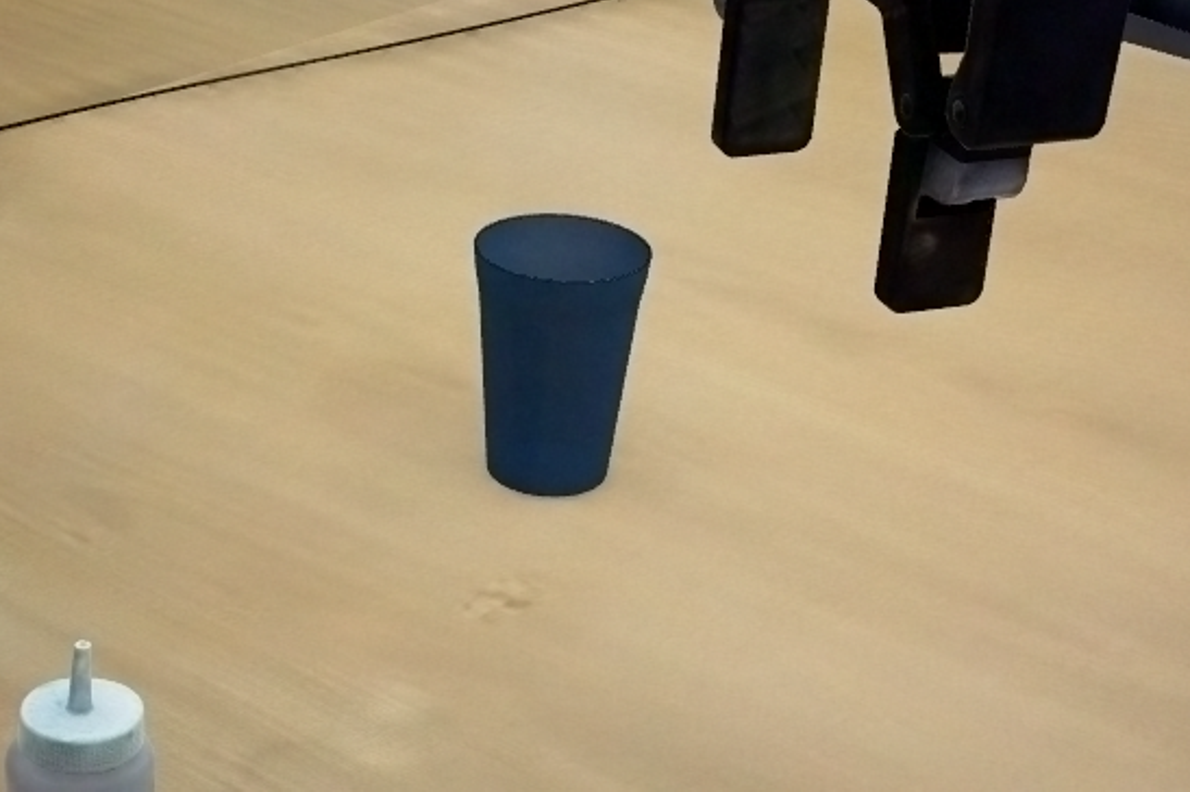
The blue cup at (549, 399) appears at a camera distance of 1.47 m.
The real width of the blue cup at (549, 399) is roughly 0.07 m.
End to end, the blue cup at (549, 399) spans about 0.14 m.
